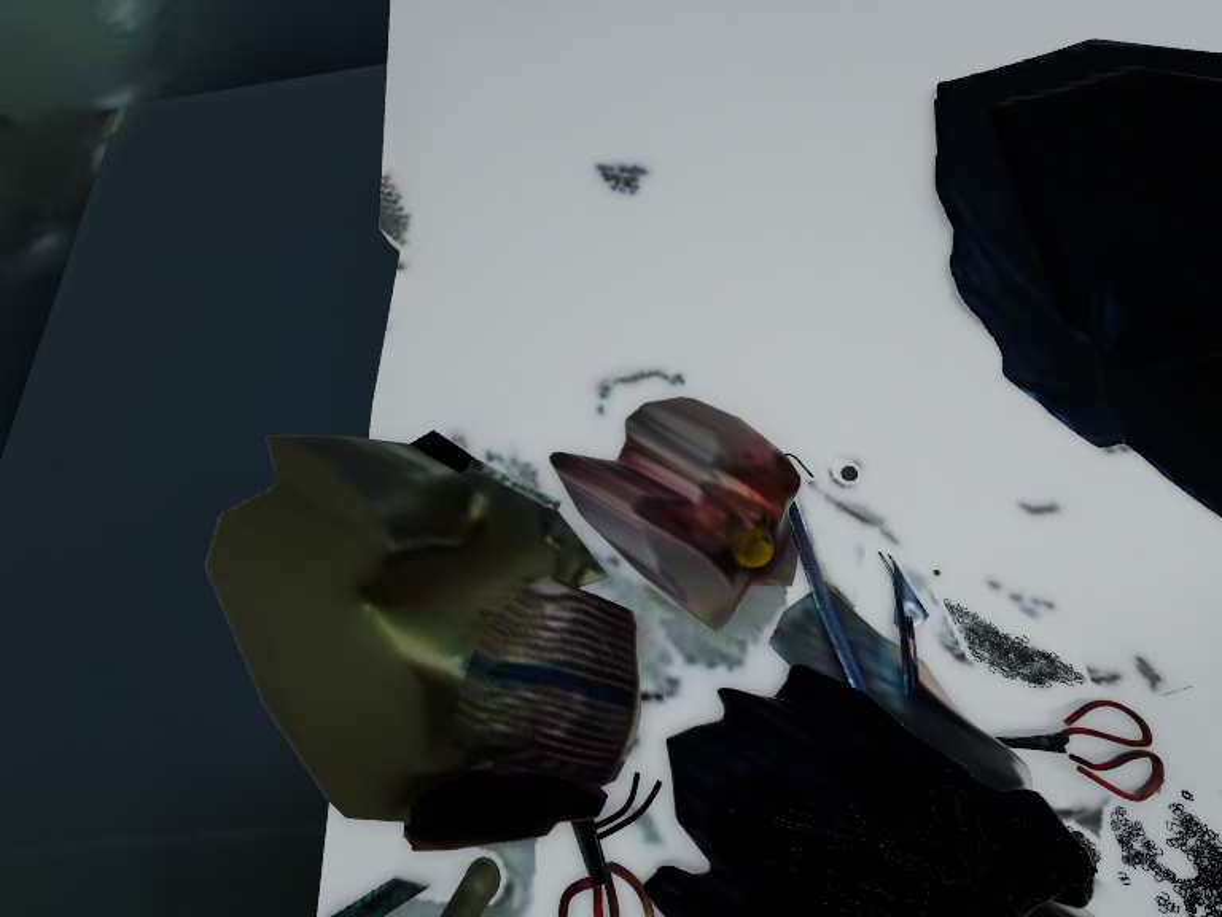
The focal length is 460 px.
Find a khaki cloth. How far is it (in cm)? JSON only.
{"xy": [371, 666], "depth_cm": 57.2}
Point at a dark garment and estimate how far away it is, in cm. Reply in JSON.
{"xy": [1143, 400], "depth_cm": 64.1}
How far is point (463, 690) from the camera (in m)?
0.569
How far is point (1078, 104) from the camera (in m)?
0.766
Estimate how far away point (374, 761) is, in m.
0.560
